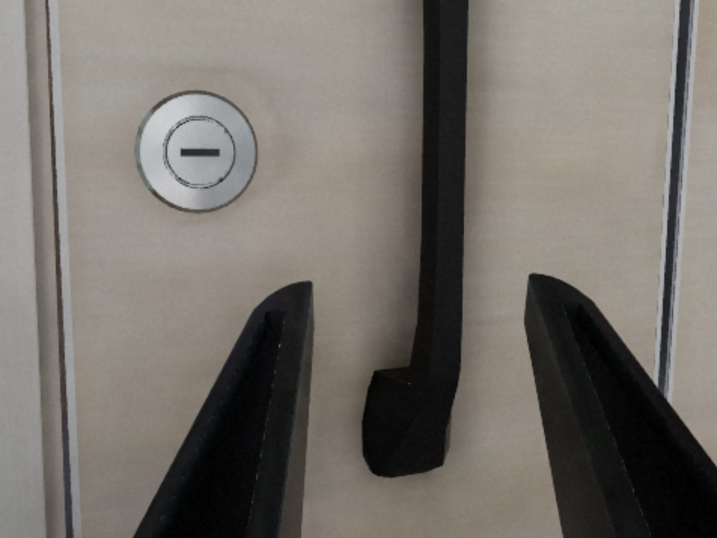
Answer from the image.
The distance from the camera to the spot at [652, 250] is 0.186m.
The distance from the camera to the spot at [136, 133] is 0.140m.
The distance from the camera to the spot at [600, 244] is 0.180m.
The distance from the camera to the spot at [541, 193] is 0.172m.
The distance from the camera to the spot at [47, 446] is 0.142m.
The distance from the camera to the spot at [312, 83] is 0.150m.
